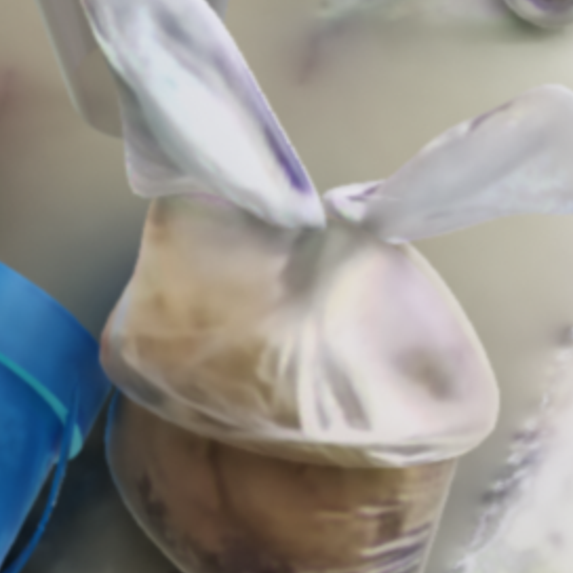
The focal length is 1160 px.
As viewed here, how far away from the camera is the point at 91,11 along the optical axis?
0.280 metres

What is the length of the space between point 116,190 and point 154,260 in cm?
15.7

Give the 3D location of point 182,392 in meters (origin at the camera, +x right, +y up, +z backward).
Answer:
(-0.028, -0.029, -0.308)

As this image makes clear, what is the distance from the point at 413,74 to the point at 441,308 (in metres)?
0.218

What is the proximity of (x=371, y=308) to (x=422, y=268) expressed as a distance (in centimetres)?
2.5

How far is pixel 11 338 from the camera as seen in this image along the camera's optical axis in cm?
31.1

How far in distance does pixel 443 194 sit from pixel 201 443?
9.8 cm

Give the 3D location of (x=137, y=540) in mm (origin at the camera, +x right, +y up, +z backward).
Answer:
(-49, -85, -379)

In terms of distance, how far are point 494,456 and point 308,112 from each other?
165 mm

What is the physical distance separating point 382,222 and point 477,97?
0.681 ft

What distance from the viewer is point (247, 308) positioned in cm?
29.1

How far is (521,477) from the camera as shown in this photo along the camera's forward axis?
40.1 cm

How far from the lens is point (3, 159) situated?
0.463 m

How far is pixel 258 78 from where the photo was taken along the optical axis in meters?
0.493

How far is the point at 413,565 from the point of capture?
13.11 inches

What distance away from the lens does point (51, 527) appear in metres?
0.380

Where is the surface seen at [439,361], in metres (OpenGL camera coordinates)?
(0.038, -0.019, -0.295)

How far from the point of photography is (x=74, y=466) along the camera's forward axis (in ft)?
1.287
